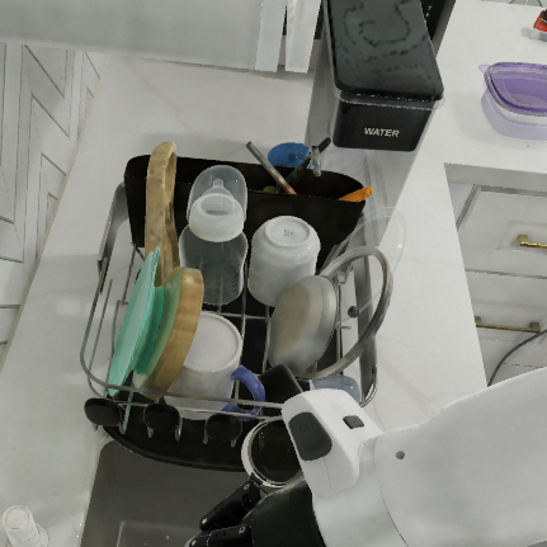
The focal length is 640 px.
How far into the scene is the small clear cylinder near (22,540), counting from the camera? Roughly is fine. 23 inches
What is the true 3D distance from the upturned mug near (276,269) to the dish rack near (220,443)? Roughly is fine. 9 inches
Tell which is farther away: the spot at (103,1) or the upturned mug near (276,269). The upturned mug near (276,269)
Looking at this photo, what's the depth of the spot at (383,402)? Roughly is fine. 33 inches
